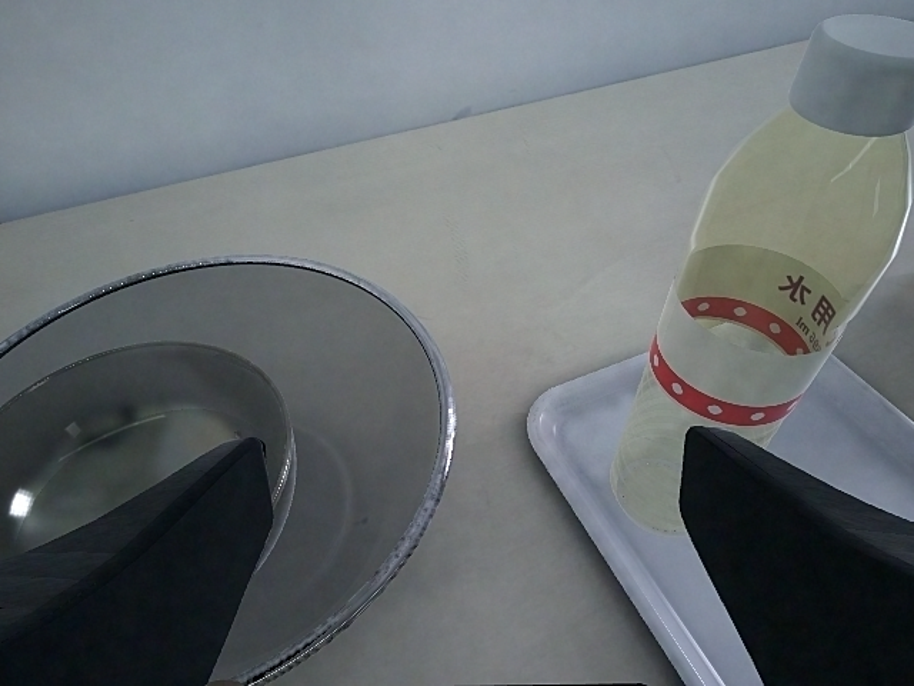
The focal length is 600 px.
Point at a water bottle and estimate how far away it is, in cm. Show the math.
Pixel: (783, 310)
Opposite edges: (693, 220), (848, 322)
Apparent span = √((848 − 693)² + (322 − 220)²) = 186 px
Physical span ≈ 5.4 cm
Depth = focal length × physical span ÷ apparent span = 600 × 5.4 ÷ 186 = 17.4 cm
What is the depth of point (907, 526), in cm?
7.9
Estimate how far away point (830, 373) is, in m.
0.35
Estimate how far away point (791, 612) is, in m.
0.09
